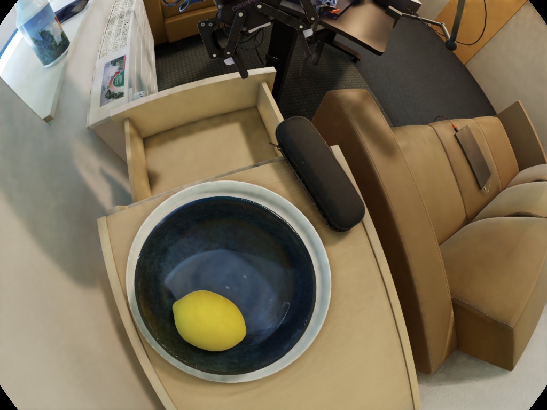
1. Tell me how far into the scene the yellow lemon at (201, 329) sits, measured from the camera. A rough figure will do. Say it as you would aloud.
eighteen centimetres
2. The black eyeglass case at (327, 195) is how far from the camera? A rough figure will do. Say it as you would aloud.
twenty-nine centimetres
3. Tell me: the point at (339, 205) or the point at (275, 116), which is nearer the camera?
the point at (339, 205)
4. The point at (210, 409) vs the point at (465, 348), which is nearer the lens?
the point at (210, 409)
